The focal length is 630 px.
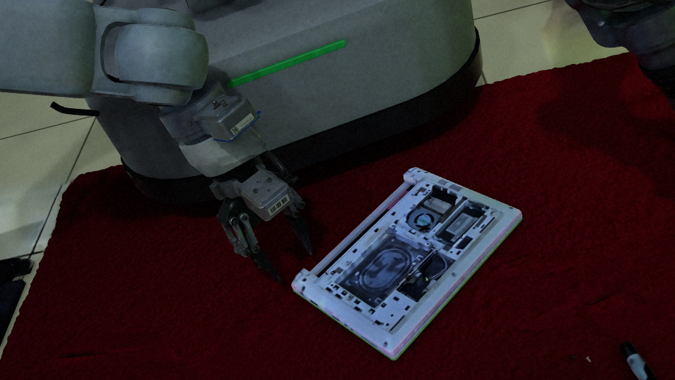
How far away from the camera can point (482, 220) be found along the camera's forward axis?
791 millimetres

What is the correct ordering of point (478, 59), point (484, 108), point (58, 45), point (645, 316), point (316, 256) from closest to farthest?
point (58, 45), point (645, 316), point (316, 256), point (478, 59), point (484, 108)

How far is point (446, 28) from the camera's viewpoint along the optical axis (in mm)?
835

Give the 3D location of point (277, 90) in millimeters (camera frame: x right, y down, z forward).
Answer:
(-78, -129, 812)

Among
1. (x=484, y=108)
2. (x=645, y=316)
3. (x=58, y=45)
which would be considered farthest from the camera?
(x=484, y=108)

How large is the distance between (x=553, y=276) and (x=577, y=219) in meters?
0.094

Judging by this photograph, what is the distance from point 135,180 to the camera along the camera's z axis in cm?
92.7

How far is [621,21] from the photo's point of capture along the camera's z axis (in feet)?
1.941

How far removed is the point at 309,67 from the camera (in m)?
0.802

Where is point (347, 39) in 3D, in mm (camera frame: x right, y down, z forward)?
(13, -191, 792)

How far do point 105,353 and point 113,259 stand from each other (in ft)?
0.577

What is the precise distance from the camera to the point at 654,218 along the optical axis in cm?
74.6

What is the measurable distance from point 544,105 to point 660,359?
0.443 meters

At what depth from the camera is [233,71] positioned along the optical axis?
0.789m

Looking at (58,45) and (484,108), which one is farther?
(484,108)

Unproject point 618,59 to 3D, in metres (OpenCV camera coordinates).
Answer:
(0.441, -0.204, 0.982)

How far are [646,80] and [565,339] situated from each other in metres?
0.468

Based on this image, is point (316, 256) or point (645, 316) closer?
point (645, 316)

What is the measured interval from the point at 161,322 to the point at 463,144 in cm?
49.9

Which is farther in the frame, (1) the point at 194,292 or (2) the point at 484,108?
(2) the point at 484,108

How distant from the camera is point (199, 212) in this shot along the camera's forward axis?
0.985 m

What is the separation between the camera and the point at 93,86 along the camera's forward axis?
24.54 inches

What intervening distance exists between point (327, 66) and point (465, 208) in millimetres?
257
